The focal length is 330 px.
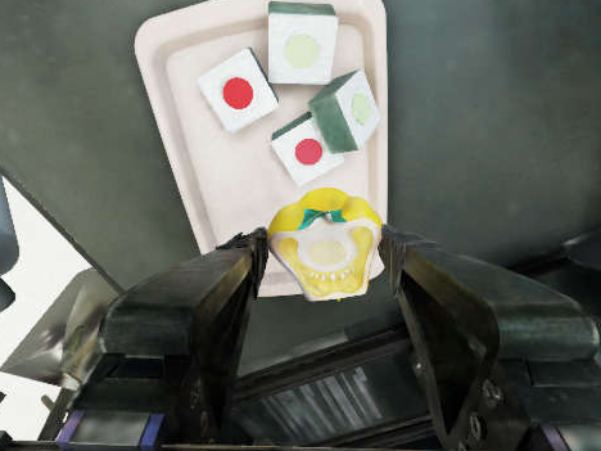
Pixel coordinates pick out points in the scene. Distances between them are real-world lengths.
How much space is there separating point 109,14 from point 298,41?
0.12 metres

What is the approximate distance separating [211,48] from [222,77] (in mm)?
27

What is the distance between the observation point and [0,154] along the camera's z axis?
8.85 inches

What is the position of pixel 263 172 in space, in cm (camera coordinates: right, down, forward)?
(-2.7, -4.0, 24.1)

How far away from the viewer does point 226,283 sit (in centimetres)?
9.1

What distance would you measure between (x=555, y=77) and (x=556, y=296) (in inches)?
8.79

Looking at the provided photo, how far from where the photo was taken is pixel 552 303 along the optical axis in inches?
2.76

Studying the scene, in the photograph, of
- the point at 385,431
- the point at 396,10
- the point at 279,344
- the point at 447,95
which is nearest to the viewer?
the point at 396,10

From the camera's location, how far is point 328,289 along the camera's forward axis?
16.5 cm

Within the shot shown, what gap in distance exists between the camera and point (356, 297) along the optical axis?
318mm

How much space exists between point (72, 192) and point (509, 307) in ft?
0.92

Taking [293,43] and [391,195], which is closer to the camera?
[293,43]

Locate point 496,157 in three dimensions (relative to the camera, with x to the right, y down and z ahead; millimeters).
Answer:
(148, -52, 251)

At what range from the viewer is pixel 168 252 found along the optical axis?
10.93 inches

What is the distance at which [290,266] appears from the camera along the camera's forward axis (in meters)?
0.15

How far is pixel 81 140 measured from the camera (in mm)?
224

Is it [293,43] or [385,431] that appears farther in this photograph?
[385,431]

